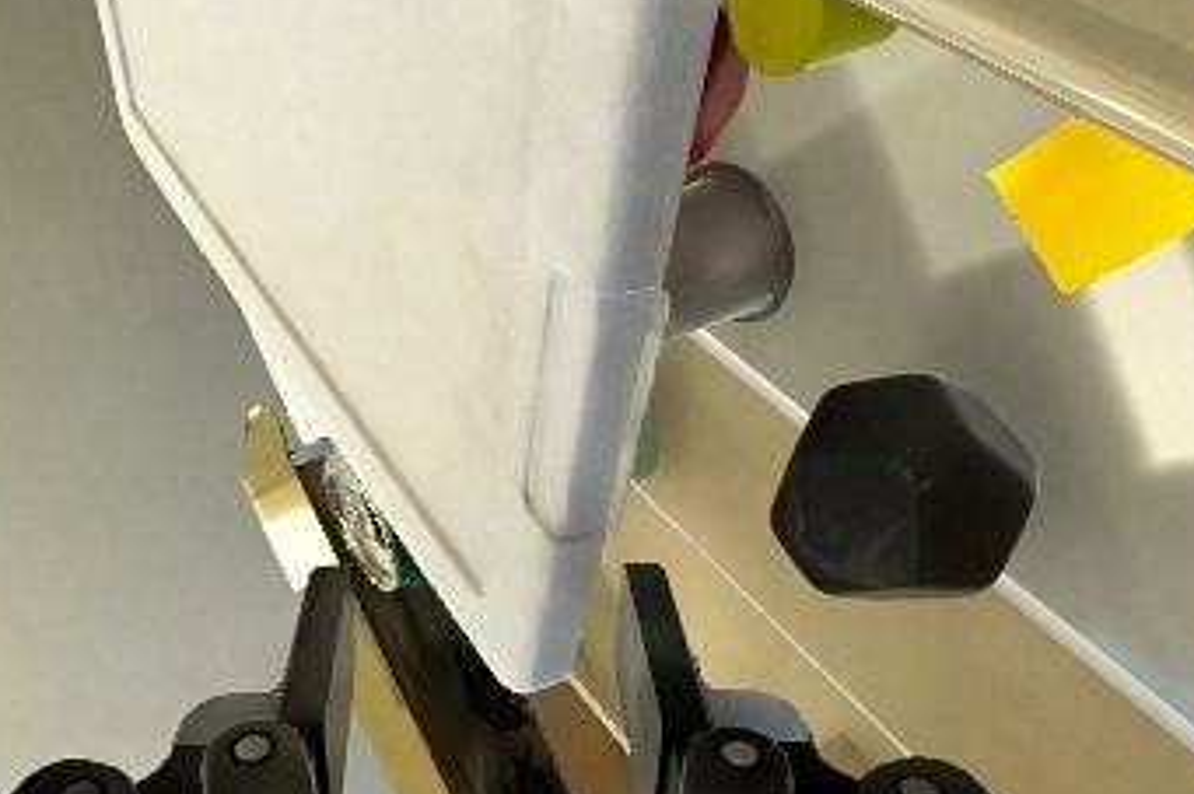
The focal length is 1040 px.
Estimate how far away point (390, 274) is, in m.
0.247
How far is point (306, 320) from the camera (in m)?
0.318
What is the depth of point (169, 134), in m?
0.392
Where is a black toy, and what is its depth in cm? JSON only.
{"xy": [922, 452], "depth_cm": 23.8}
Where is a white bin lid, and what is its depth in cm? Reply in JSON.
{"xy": [449, 57], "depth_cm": 18.8}
